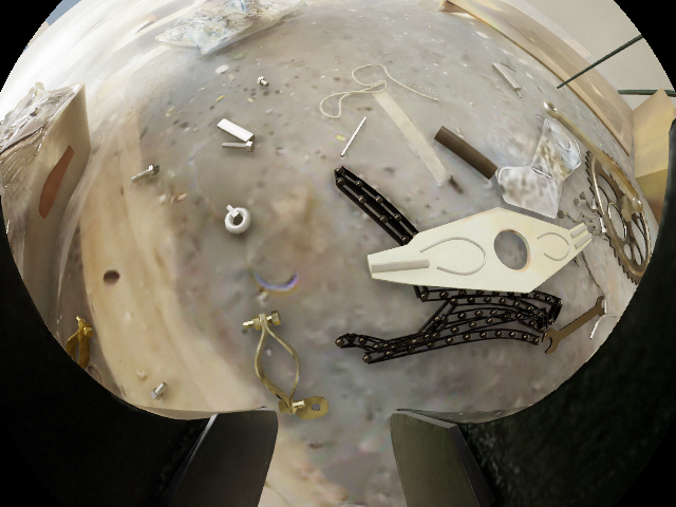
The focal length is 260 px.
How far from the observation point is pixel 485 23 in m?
0.301

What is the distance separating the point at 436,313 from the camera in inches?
6.15

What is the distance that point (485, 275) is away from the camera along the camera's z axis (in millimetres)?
158

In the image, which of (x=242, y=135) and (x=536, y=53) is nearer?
(x=242, y=135)

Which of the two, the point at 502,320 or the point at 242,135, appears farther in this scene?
the point at 242,135

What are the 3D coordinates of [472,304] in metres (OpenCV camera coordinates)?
(0.092, 0.035, 0.157)

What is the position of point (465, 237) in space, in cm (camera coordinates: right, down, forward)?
(8.9, -1.1, 16.4)

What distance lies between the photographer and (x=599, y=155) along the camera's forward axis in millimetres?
187

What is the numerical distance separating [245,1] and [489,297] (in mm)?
474

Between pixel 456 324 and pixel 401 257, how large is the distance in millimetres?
59

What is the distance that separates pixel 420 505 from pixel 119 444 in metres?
0.072

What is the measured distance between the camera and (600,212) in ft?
0.632

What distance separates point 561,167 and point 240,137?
32.4 cm

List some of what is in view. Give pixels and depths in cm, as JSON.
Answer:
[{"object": "bicycle chainring", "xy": [625, 206], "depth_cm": 18.7}, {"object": "cream hexagonal plate", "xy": [549, 244], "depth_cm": 16.7}, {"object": "crumpled plastic bag", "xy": [521, 190], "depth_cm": 18.1}, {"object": "spanner", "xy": [586, 317], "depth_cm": 16.0}, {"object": "black bicycle chain", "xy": [415, 340], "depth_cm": 15.0}, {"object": "brass clamp", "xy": [288, 402], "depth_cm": 13.7}]

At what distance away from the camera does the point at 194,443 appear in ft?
0.122

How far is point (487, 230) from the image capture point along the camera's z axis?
167 mm

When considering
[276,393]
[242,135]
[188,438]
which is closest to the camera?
[188,438]

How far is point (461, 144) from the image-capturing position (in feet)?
0.605
